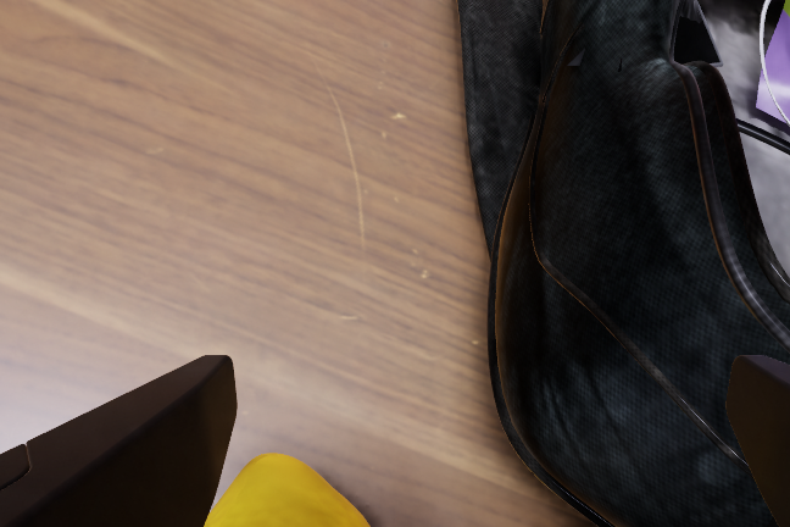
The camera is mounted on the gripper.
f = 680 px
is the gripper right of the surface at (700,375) no
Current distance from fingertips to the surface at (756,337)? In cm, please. about 9.7cm
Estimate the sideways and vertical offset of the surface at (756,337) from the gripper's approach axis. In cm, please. right: 7.5cm; down: 2.0cm
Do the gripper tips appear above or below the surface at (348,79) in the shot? below
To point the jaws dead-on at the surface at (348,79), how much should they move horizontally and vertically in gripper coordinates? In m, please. left: 0.041m; up: 0.030m
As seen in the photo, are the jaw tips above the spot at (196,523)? yes
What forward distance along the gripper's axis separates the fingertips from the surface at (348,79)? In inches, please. about 8.4in
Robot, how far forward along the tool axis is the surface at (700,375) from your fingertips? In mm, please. about 61mm
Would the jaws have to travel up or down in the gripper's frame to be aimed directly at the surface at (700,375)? down
